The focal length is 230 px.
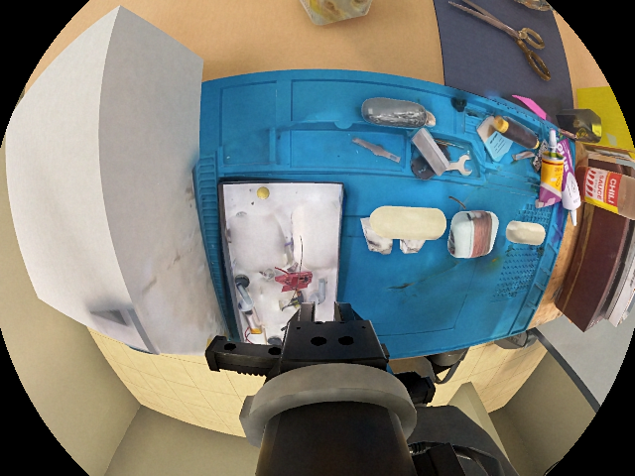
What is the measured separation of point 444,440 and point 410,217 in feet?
0.856

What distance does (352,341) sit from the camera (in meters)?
0.078

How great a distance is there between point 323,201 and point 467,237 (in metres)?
0.129

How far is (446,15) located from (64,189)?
33.2 centimetres

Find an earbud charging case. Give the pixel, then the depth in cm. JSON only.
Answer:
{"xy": [474, 224], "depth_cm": 16.3}

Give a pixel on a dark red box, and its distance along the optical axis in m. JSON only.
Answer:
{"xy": [567, 300], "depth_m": 0.198}

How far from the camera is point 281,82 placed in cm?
14.7

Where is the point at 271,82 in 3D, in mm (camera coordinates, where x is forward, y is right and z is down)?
(150, -37, -124)

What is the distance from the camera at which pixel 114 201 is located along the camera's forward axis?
8.1 centimetres

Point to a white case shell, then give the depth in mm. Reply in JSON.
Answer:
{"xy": [538, 231], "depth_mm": 161}

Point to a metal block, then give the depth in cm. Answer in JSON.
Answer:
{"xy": [433, 155], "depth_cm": 15.8}

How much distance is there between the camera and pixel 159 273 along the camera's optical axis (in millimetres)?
120

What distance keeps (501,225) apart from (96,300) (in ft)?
1.159

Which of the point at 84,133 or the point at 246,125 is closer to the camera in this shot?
the point at 84,133

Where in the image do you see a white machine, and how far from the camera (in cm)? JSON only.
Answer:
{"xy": [140, 151], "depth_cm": 9.5}

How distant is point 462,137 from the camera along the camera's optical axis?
6.11 inches

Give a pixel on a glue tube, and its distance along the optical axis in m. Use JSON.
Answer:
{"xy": [551, 168], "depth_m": 0.139}

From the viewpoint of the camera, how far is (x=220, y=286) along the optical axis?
207 mm

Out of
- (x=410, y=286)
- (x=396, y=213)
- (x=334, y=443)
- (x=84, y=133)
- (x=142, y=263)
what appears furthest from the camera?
(x=410, y=286)

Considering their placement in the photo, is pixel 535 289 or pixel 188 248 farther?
pixel 535 289

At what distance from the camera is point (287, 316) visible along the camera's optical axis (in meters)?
0.220

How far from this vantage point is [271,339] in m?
0.230

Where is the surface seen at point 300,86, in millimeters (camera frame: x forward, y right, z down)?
(152, -14, -120)
